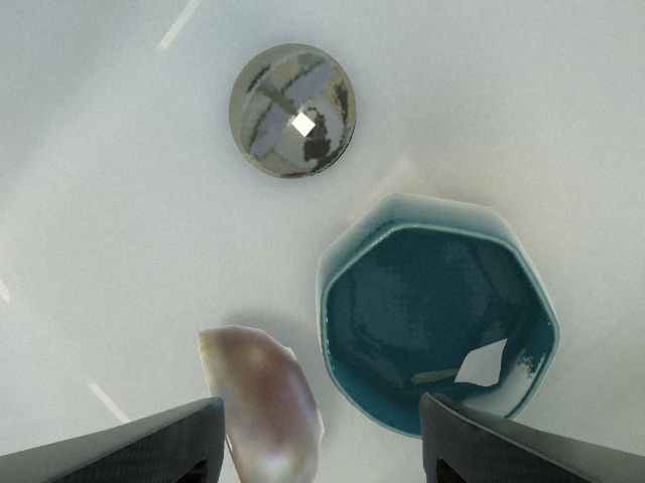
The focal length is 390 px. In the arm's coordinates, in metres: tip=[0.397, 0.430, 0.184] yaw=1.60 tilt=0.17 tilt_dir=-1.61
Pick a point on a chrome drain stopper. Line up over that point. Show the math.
Chrome drain stopper: at (306, 87)
Going straight down, the gripper lands at: (360, 292)
Offset right in the picture: about -0.027 m
Offset up in the picture: about 0.104 m
Picture right, in the arm's axes = (cos(yaw), sin(yaw)) = (cos(1.60), sin(1.60)) = (-0.029, 1.000)
Picture up, in the arm's axes = (-sin(yaw), cos(yaw)) = (-1.000, -0.029)
Move = offset right * picture right + offset up * picture up = -0.027 * (-0.029, 1.000) + 0.104 * (-1.000, -0.029) = (-0.103, -0.030) m
Target = tip + move = (0.397, 0.430) + (-0.103, -0.030) = (0.294, 0.400) m
Length of the move = sqrt((-0.103)^2 + (-0.030)^2) = 0.107 m
Lined up before the move (within 0.02 m)? 0.107 >= 0.02, so no
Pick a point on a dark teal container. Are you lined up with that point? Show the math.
Dark teal container: at (458, 259)
Going straight down, the gripper lands at: (360, 292)
Offset right in the picture: about 0.049 m
Offset up in the picture: about 0.020 m
Picture right, in the arm's axes = (cos(yaw), sin(yaw)) = (cos(1.60), sin(1.60)) = (-0.029, 1.000)
Picture up, in the arm's axes = (-sin(yaw), cos(yaw)) = (-1.000, -0.029)
Move = offset right * picture right + offset up * picture up = 0.049 * (-0.029, 1.000) + 0.020 * (-1.000, -0.029) = (-0.021, 0.048) m
Target = tip + move = (0.397, 0.430) + (-0.021, 0.048) = (0.376, 0.478) m
Length of the move = sqrt((-0.021)^2 + 0.048^2) = 0.052 m
Lined up (within 0.02 m)? 0.052 >= 0.02, so no
